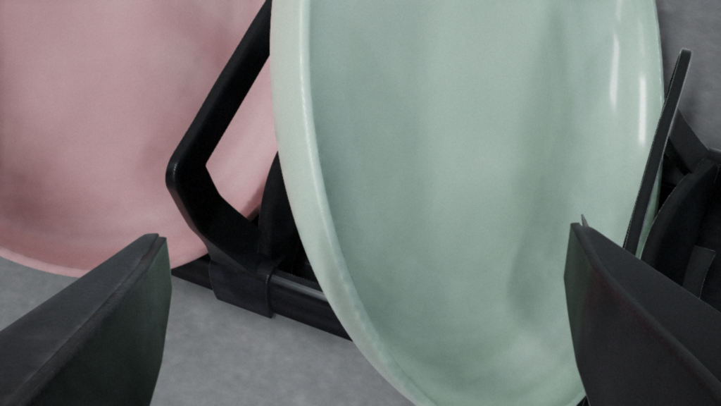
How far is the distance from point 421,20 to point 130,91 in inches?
4.69

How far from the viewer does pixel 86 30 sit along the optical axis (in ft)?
0.970

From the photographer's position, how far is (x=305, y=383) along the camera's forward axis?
0.310 meters

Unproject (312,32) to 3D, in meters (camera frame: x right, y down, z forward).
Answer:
(-0.012, -0.041, 0.210)

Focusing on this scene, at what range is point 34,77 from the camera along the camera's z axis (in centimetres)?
28.1

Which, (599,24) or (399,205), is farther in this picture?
(599,24)

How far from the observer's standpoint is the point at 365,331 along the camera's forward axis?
18.8 cm

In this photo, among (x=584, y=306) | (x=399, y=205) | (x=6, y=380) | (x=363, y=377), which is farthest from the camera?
(x=363, y=377)

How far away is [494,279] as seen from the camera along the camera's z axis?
276 millimetres

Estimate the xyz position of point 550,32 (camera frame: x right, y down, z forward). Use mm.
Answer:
(67, -60, 305)

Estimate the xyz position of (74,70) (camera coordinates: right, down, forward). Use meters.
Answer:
(-0.097, -0.045, 0.292)

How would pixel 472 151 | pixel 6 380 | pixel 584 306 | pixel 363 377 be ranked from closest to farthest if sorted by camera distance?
pixel 6 380
pixel 584 306
pixel 472 151
pixel 363 377

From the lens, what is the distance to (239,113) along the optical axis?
347 mm

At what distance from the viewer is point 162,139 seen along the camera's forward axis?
1.053 feet

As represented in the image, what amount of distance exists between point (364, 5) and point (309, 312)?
126mm

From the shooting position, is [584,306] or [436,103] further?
[436,103]

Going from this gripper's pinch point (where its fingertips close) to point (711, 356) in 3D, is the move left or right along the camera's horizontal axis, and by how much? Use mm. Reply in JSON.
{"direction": "right", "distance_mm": 35}

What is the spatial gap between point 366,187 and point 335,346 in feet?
0.350

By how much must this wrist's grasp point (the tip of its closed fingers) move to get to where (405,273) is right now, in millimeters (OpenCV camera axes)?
(12, 10, 112)

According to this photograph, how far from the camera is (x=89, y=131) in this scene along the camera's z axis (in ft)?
0.974

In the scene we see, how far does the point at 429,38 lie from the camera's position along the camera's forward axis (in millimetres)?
249

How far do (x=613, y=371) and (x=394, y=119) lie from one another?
0.455 ft

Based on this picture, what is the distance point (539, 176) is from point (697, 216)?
6.4 cm

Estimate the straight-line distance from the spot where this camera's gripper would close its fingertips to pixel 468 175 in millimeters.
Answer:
141

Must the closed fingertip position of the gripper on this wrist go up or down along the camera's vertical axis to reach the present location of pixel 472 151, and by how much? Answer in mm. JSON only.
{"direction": "up", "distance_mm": 25}

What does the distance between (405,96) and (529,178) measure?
0.073 m
